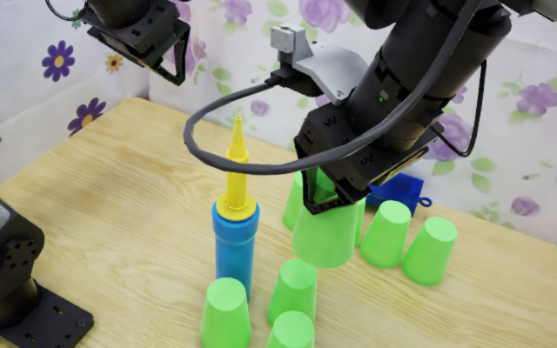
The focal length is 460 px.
The distance from the camera to pixel (184, 30) is 50.6 centimeters.
The distance from the camera to pixel (419, 38) is 25.8 centimeters.
The distance from the camera to the green cup at pixel (332, 247) is 41.2 centimeters.
The distance from the camera to pixel (191, 216) is 69.3 centimeters.
The distance from the camera to pixel (109, 283) is 59.5 centimeters.
The distance from the camera to pixel (468, 95) is 65.8 centimeters.
The image puts pixel (234, 155) at a depth of 43.9 centimeters.
